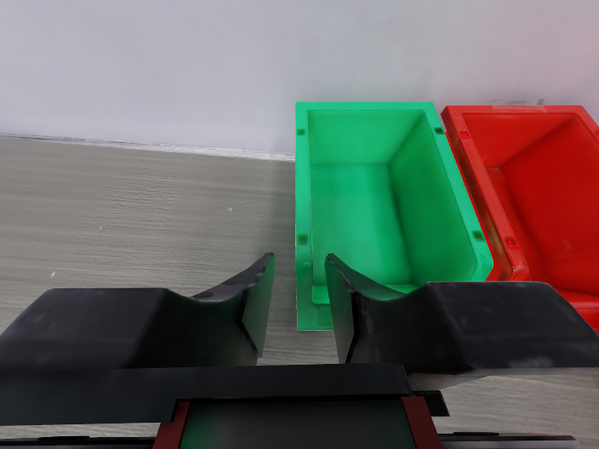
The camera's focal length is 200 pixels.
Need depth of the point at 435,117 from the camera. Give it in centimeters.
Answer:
16.3 cm.
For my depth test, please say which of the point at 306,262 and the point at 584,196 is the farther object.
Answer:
The point at 584,196.
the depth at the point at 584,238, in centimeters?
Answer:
16.6 cm.
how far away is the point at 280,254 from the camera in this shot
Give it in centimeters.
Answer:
20.3 cm.
